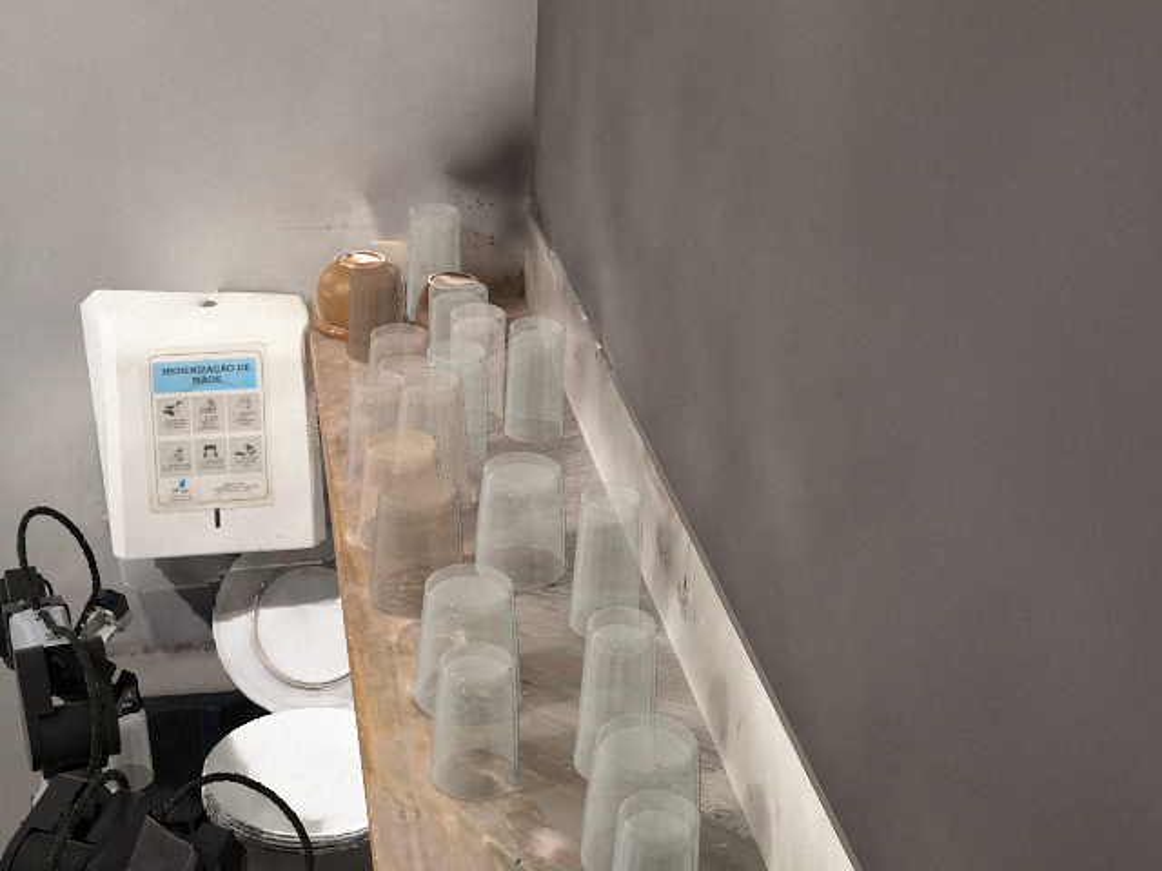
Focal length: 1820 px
> What distance is there between the white dispenser near (177, 420) and the glass near (541, 389) in m?
around 0.53 m
> The glass near (541, 389), length end to end in m?
around 0.14 m
> In this image, is the glass near (541, 389) narrower than 0.1 m? (yes/no)
yes
> Tell me how far into the scene the glass near (541, 389) sits, measured from the camera. Answer in m.
around 2.00 m
